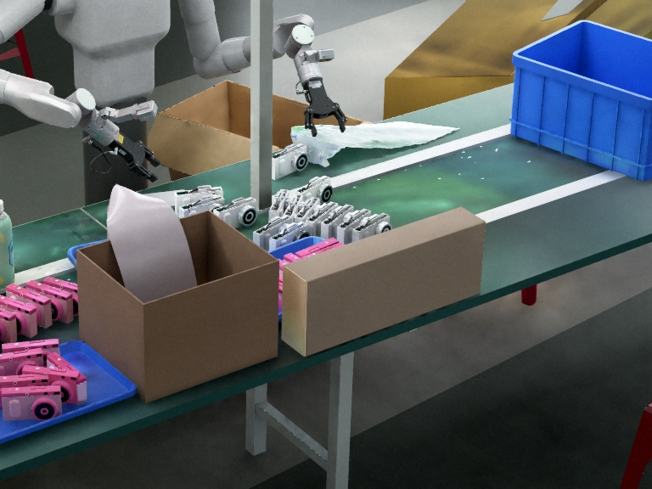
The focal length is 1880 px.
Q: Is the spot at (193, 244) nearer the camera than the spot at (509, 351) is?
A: yes
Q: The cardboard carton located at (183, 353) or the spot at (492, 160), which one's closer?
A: cardboard carton located at (183, 353)
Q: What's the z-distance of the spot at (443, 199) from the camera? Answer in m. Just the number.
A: 4.71
